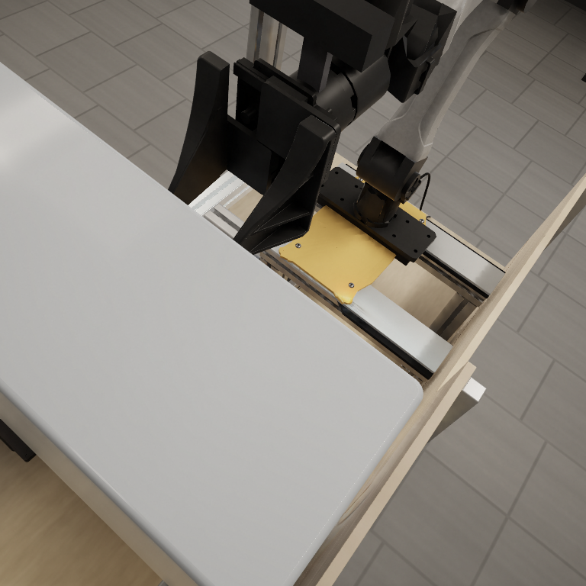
(1) From this vantage point, how far off is the surface at column 342, row 346?
1: 0.14 m
2: 0.29 m
Solution: 2
(2) Which is at less depth: the surface at column 422, row 511 or the surface at column 69, row 525?
1: the surface at column 69, row 525
2: the surface at column 422, row 511
Solution: 1
(3) Which is closer to where the photo was taken from, the surface at column 91, row 149 or the surface at column 407, row 538?
1: the surface at column 407, row 538
2: the surface at column 91, row 149
Solution: 2
(4) Determine the distance from the surface at column 422, row 511 to the surface at column 464, row 552.
1: 0.30 m
2: 0.04 m
3: 0.08 m
4: 0.15 m
Solution: 4
(5) Could you tell me how far apart the surface at column 515, row 453 and the surface at column 342, row 346 really are?
1: 0.80 m
2: 3.48 m
3: 7.26 m
4: 1.66 m
Solution: 4
(6) Where along the depth axis is the surface at column 515, row 453, counting from the camera?
1: 3.32 m
2: 1.73 m
Solution: 2
